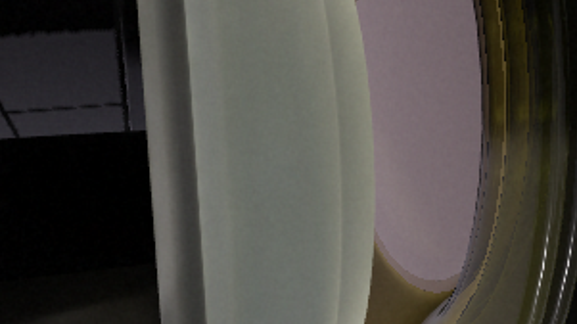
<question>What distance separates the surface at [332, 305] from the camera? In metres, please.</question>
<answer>0.103</answer>
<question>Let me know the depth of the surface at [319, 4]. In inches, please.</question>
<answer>4.0</answer>
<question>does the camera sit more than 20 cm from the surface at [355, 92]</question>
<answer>no</answer>
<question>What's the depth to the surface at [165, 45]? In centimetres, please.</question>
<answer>4.9</answer>
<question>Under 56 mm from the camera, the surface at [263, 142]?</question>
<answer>no</answer>
